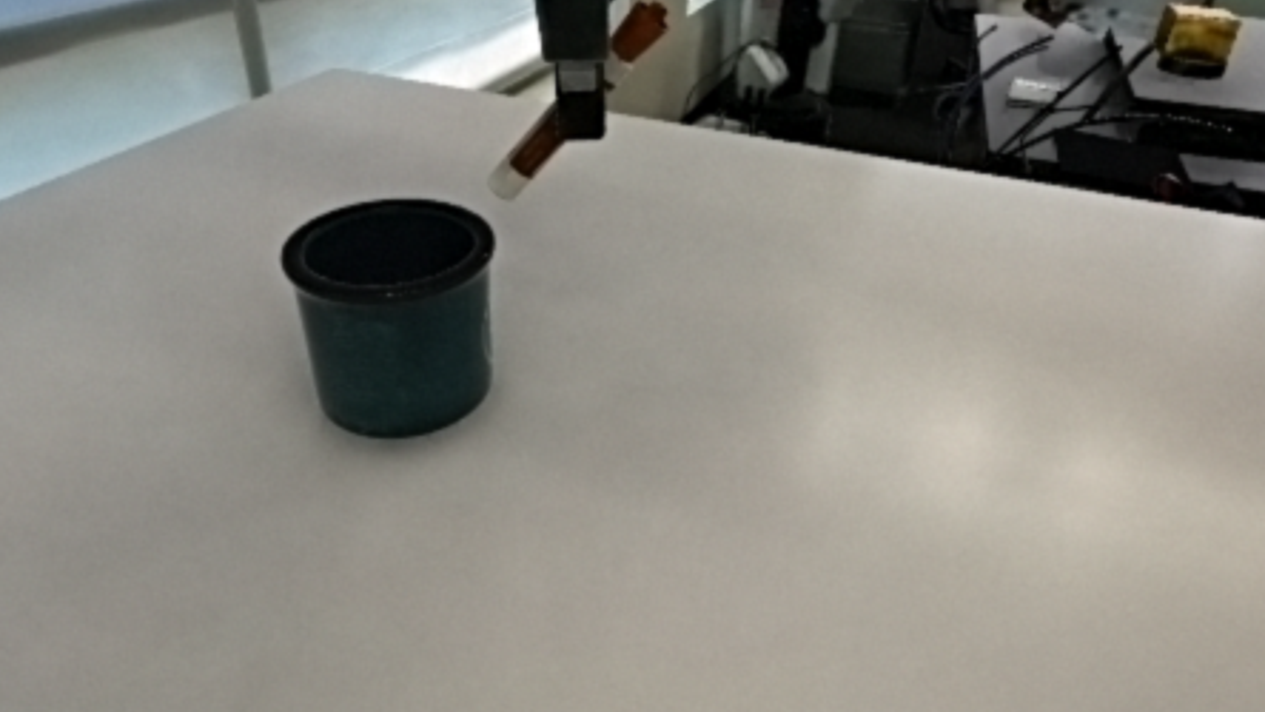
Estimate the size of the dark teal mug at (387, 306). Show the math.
Actual span: about 12.9 cm
Opposite edges: (387, 200), (387, 438)
Apparent span = 438 - 200 = 238 px
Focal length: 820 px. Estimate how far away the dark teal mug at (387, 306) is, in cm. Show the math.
Distance = focal length * actual span / apparent span = 820 * 12.9 / 238 = 44.4 cm
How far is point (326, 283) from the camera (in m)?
0.376
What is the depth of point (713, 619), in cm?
33.6
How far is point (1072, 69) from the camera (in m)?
1.374
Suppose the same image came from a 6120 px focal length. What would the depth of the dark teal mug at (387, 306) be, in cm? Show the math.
Distance = focal length * actual span / apparent span = 6120 * 12.9 / 238 = 331.7 cm
